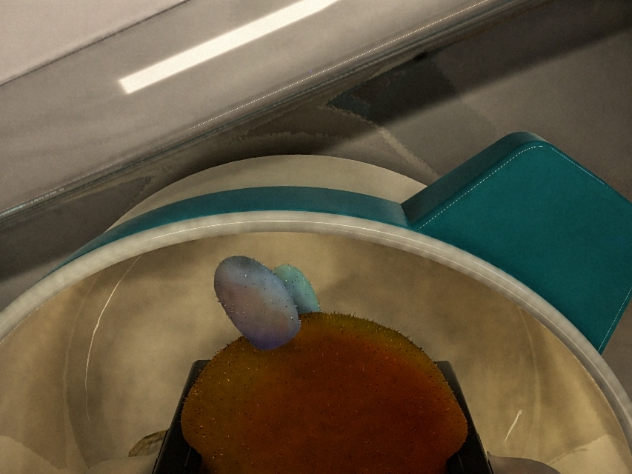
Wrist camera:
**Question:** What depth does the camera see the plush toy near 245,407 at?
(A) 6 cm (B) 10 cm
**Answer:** (B)

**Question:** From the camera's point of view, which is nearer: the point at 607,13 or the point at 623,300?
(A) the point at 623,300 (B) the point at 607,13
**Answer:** (A)

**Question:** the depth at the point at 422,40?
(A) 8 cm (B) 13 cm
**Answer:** (A)

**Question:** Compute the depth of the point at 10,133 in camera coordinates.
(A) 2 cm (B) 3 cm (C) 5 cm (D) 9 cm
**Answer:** (D)

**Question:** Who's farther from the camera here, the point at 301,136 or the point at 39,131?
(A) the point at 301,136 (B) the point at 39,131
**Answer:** (A)

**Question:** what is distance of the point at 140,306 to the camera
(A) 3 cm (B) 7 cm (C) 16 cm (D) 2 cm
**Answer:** (C)

